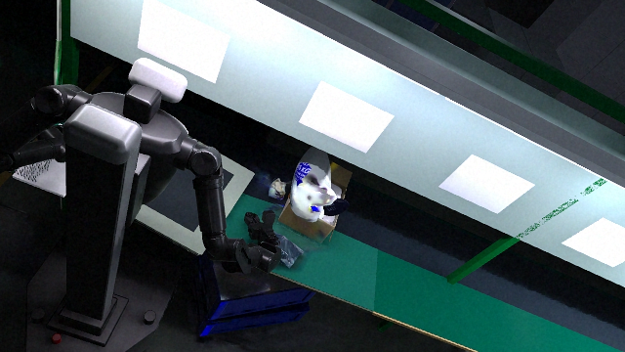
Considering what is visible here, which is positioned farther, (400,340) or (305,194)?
(400,340)

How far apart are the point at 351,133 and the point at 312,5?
627mm

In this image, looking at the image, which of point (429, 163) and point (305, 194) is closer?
point (429, 163)

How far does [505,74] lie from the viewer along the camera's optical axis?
1.35 meters

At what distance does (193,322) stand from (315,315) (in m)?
0.74

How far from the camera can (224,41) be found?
1.43 m

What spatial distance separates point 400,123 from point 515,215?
687 mm

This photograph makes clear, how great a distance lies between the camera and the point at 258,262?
1566mm

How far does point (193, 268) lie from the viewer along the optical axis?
2406mm

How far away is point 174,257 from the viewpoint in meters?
2.45

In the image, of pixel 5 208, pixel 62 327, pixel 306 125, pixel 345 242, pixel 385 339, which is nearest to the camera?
pixel 306 125

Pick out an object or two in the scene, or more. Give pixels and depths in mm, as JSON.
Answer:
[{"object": "brown cardboard box", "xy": [319, 234], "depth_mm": 1970}, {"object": "blue bin", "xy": [208, 270], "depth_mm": 2183}]

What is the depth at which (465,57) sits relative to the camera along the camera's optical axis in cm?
133.4

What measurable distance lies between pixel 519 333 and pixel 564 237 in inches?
26.35

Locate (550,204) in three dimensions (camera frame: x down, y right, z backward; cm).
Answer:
(11.8, 97.0, -171.2)

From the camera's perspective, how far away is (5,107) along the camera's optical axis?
8.513 feet

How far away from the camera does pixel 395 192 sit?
142.51 inches

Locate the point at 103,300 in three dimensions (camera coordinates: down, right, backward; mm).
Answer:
(472, -795, -1592)
